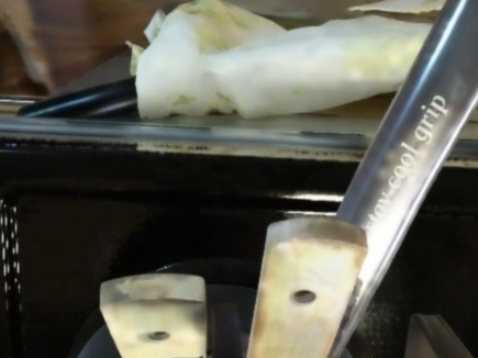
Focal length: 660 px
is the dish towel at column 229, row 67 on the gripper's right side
no
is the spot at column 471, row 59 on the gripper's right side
yes
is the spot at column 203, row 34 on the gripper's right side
no
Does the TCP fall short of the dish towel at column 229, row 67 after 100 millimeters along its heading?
yes
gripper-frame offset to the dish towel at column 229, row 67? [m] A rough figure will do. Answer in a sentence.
Measured from the fingertips in the gripper's own frame, the dish towel at column 229, row 67 lies 0.02 meters left, 0.06 meters up and 0.24 meters forward.
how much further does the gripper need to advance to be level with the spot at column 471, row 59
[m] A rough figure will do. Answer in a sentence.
The fingertips would draw level with the spot at column 471, row 59 after a forward move of 0.07 meters.
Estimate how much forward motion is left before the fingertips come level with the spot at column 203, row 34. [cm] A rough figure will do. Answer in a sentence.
In the gripper's forward direction, the gap from the tips to the spot at column 203, row 34 measures 28 centimeters.
